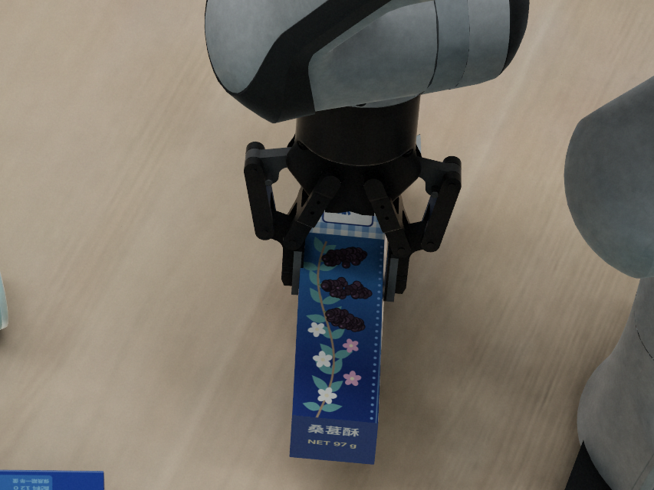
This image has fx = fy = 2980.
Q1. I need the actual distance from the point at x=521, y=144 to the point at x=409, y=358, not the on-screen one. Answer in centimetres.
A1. 19 cm.

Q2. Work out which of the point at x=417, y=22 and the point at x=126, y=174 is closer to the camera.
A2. The point at x=417, y=22.

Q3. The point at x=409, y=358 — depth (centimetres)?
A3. 196 cm.

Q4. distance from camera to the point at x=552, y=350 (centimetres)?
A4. 197 cm.

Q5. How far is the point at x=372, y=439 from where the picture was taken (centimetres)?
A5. 185 cm.

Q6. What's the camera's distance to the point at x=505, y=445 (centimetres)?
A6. 193 cm.

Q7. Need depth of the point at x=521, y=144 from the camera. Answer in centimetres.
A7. 206 cm.

